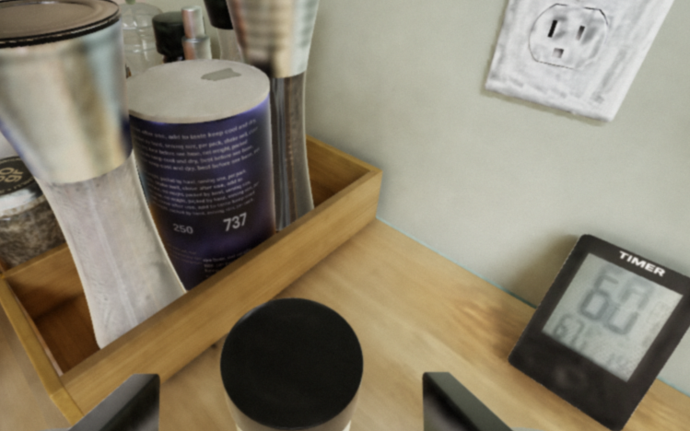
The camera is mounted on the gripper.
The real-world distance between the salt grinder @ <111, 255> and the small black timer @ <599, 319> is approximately 26.3 centimetres.
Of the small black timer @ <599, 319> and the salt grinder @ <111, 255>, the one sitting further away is the small black timer.
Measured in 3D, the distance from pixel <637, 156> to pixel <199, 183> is 23.3 centimetres.
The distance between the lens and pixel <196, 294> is 22.5 centimetres.
